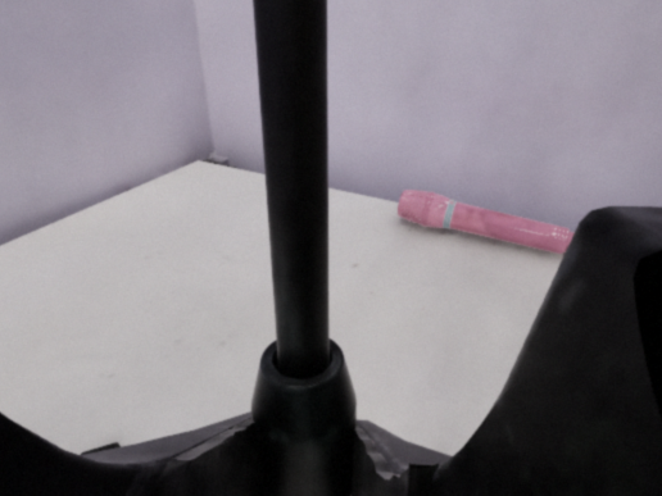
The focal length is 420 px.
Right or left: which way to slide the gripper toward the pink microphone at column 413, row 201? Right
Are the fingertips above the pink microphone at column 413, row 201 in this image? No
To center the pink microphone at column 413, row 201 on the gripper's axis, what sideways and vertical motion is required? Right: 0.101 metres / down: 0.088 metres
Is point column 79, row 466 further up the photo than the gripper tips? No
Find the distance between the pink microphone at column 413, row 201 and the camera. Approx. 0.533 metres
